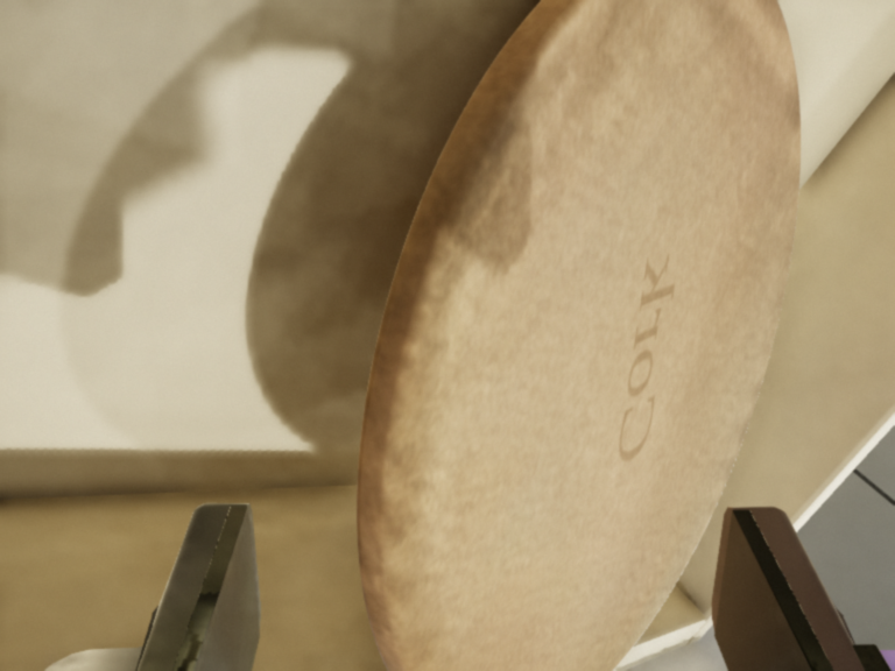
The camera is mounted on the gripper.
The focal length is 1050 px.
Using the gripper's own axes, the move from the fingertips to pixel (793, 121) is 8.8 cm to the right, 2.8 cm up and 15.3 cm forward.
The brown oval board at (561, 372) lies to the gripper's right.
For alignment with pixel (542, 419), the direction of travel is right.
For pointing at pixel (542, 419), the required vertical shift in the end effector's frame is down.
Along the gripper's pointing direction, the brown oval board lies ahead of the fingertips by 6.1 cm.
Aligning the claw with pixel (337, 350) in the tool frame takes 3.1 cm to the left and 1.2 cm down.
